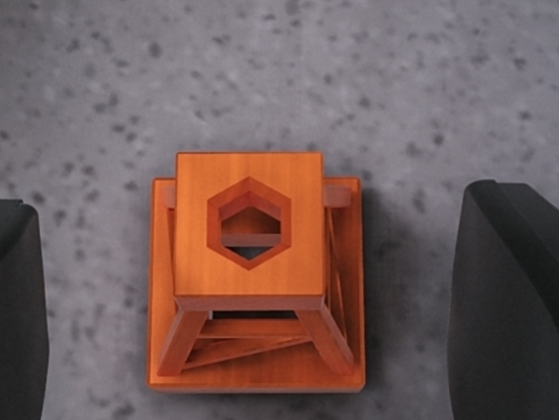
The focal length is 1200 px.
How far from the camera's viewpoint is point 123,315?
17.5cm

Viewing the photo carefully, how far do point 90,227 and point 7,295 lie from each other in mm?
72

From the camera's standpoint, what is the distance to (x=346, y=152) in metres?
0.181

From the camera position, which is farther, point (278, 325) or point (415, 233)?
point (415, 233)

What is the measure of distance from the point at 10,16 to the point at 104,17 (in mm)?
15

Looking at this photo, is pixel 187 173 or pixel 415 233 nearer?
pixel 187 173

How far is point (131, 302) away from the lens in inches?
6.90

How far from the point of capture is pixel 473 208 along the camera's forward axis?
0.373 feet

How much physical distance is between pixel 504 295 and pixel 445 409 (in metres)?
0.072

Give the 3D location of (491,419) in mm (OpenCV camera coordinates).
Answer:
(19, 19, 109)

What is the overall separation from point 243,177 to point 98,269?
0.155 feet

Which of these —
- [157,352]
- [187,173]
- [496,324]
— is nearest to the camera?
[496,324]

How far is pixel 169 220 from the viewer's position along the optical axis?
0.541 feet

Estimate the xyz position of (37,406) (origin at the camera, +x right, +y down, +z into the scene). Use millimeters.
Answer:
(-24, 20, 120)

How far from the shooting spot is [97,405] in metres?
0.171

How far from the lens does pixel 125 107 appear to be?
183 millimetres

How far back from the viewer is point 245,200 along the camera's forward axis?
0.141 meters
